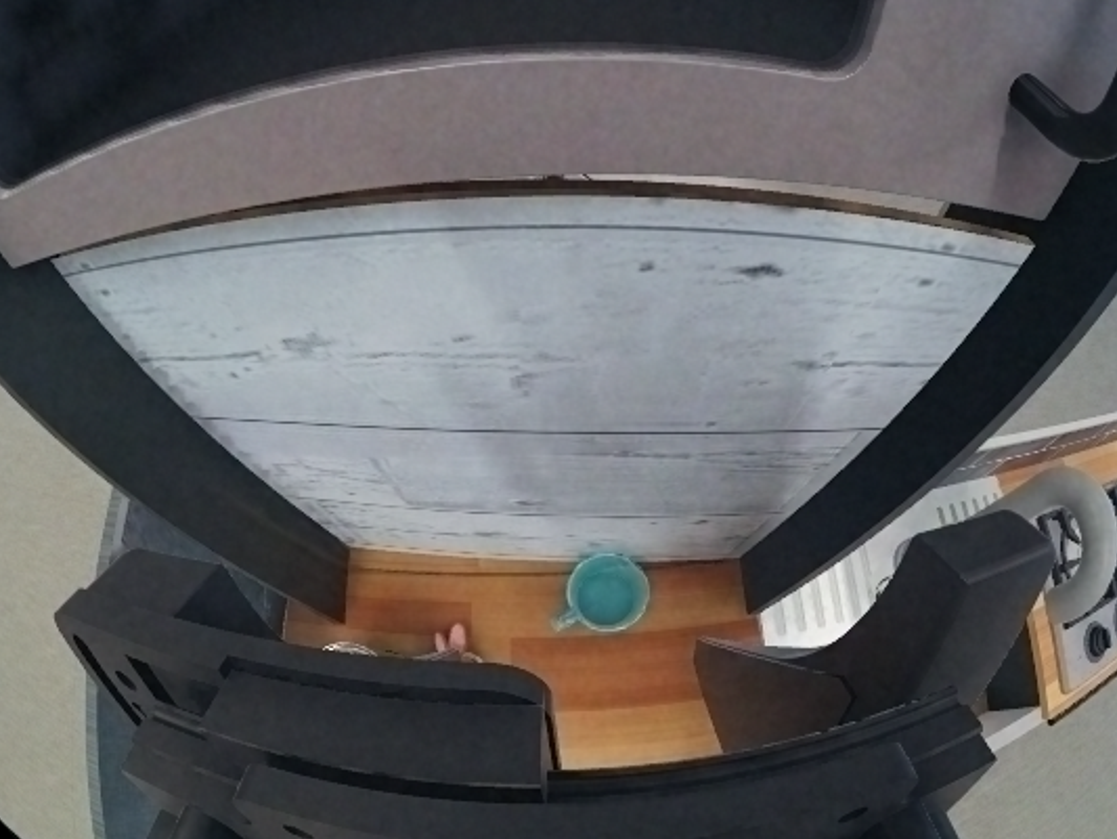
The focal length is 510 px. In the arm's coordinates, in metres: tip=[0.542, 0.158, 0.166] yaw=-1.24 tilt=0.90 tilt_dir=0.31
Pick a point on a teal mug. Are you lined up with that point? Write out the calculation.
Teal mug: at (615, 577)
Spot straight below the gripper: (574, 668)
Gap right in the picture ≈ 0.035 m
Gap up in the picture ≈ 0.071 m
Picture right, in the arm's axes = (cos(yaw), sin(yaw)) = (cos(-1.24), sin(-1.24)) = (0.325, -0.946)
Picture up, in the arm's axes = (-sin(yaw), cos(yaw)) = (0.946, 0.325)
Move = gap right · picture right + gap up · picture up = 0.035 · (0.325, -0.946) + 0.071 · (0.946, 0.325) = (0.079, -0.010) m
New position = tip + move = (0.542, 0.158) + (0.079, -0.010) = (0.621, 0.148) m
Distance to move = √(0.079² + (-0.010)²) = 0.080 m
Lined up (within 0.02 m)? 0.080 ≥ 0.02, so no
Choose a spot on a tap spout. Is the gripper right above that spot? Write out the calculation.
Tap spout: at (1063, 479)
Spot straight below the gripper: (574, 668)
Gap right in the picture ≈ 0.304 m
Gap up in the picture ≈ 0.041 m
Picture right, in the arm's axes = (cos(yaw), sin(yaw)) = (cos(-1.24), sin(-1.24)) = (0.325, -0.946)
Picture up, in the arm's axes = (-sin(yaw), cos(yaw)) = (0.946, 0.325)
Move = gap right · picture right + gap up · picture up = 0.304 · (0.325, -0.946) + 0.041 · (0.946, 0.325) = (0.138, -0.274) m
New position = tip + move = (0.542, 0.158) + (0.138, -0.274) = (0.680, -0.116) m
Distance to move = √(0.138² + (-0.274)²) = 0.307 m
Lined up (within 0.02 m)? 0.307 ≥ 0.02, so no
